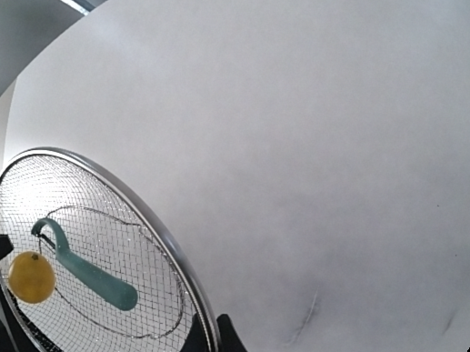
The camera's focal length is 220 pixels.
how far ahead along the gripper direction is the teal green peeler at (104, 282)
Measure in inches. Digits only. 1.6
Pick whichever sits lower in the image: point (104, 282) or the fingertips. the fingertips
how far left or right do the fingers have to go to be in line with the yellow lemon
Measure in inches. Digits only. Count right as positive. -7.0
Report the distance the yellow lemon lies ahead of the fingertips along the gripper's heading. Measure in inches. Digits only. 2.3
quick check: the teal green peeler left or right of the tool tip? left
